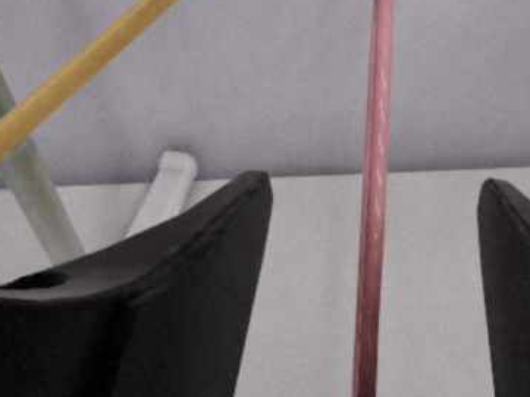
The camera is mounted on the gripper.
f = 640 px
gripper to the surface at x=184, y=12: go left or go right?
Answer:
left
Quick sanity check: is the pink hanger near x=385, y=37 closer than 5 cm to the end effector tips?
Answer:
Yes
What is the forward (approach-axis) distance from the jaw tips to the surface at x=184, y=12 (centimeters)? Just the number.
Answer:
31
